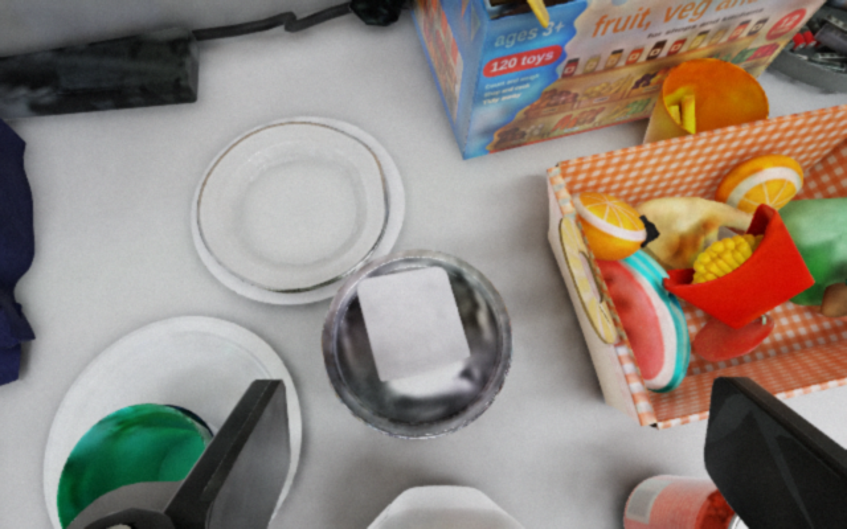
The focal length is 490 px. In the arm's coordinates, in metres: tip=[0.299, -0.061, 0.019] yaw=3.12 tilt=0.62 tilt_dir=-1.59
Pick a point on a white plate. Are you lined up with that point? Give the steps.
White plate: pixel (275, 208)
Going straight down, the gripper lands at: (457, 417)
Error right in the picture ≈ -0.142 m
Error up in the picture ≈ 0.181 m
Picture right, in the arm's axes = (cos(yaw), sin(yaw)) = (cos(3.12), sin(3.12)) = (-1.000, 0.022)
Picture up, in the arm's axes = (-sin(yaw), cos(yaw)) = (-0.022, -1.000)
Move = error right * picture right + error up * picture up = -0.142 * (-1.000, 0.022) + 0.181 * (-0.022, -1.000) = (0.138, -0.184) m
New position = tip + move = (0.299, -0.061) + (0.138, -0.184) = (0.437, -0.245) m
Distance to move = sqrt(0.138^2 + (-0.184)^2) = 0.230 m
Lined up (within 0.02 m)? 0.230 >= 0.02, so no
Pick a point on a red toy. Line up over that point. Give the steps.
Red toy: pixel (727, 292)
Going straight down, the gripper lands at: (457, 417)
Error right in the picture ≈ 0.192 m
Error up in the picture ≈ 0.087 m
Picture right, in the arm's axes = (cos(yaw), sin(yaw)) = (cos(3.12), sin(3.12)) = (-1.000, 0.022)
Picture up, in the arm's axes = (-sin(yaw), cos(yaw)) = (-0.022, -1.000)
Move = error right * picture right + error up * picture up = 0.192 * (-1.000, 0.022) + 0.087 * (-0.022, -1.000) = (-0.194, -0.083) m
New position = tip + move = (0.299, -0.061) + (-0.194, -0.083) = (0.105, -0.144) m
Distance to move = sqrt((-0.194)^2 + (-0.083)^2) = 0.211 m
Lined up already (within 0.02 m)? 0.211 >= 0.02, so no
